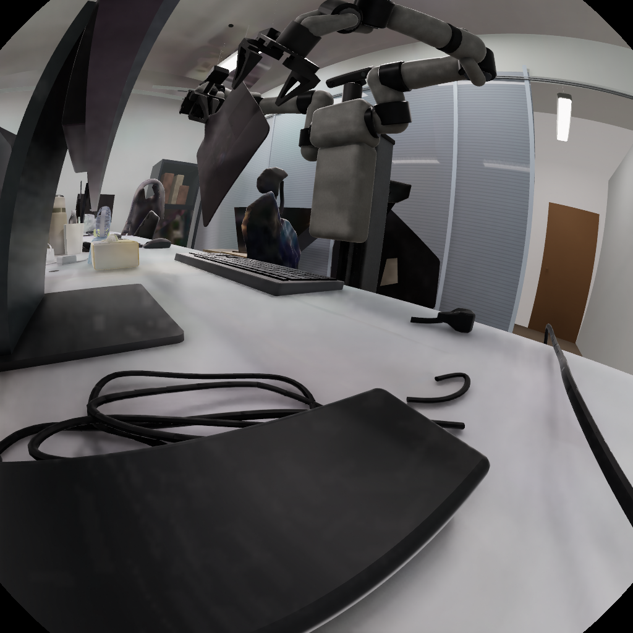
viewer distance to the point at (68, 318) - 18.3 cm.
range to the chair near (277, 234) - 137.9 cm.
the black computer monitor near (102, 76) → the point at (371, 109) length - 78.4 cm.
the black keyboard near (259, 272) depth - 41.7 cm.
